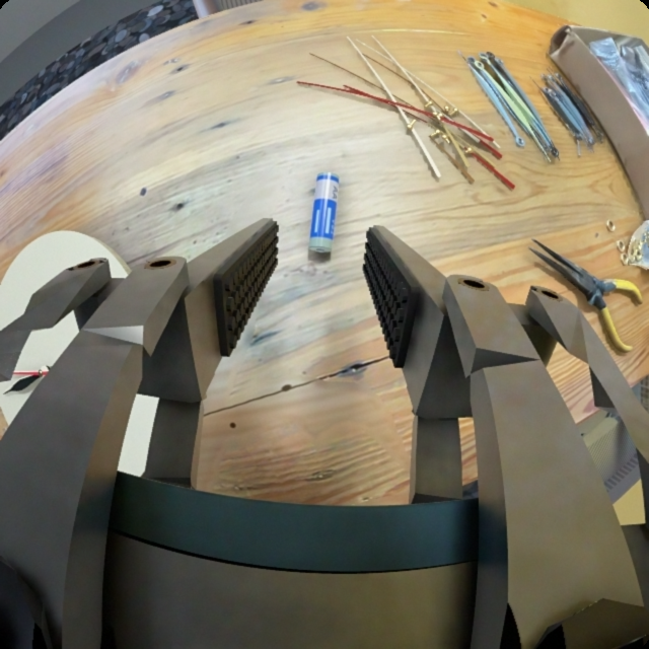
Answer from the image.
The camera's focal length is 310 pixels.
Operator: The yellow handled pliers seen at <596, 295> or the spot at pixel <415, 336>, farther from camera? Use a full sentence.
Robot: Between the spot at pixel <415, 336> and the yellow handled pliers seen at <596, 295>, the one that lies farther from the camera is the yellow handled pliers seen at <596, 295>.
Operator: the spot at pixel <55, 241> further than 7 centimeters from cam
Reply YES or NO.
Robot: YES
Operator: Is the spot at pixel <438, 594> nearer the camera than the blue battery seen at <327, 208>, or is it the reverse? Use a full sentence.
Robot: Of the spot at pixel <438, 594> and the blue battery seen at <327, 208>, the lower depth value goes to the spot at pixel <438, 594>.
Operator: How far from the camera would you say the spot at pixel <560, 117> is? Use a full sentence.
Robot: In this image, the depth of the spot at pixel <560, 117> is roughly 18.4 centimeters.
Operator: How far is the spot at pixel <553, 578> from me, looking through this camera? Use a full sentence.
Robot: From the lens, the spot at pixel <553, 578> is about 0.9 centimeters away.
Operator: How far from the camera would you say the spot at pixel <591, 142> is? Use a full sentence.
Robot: The camera sees the spot at pixel <591, 142> at a depth of 18.2 centimeters.
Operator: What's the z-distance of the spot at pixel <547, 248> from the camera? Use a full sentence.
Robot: The distance from the camera to the spot at pixel <547, 248> is 18.2 centimeters.
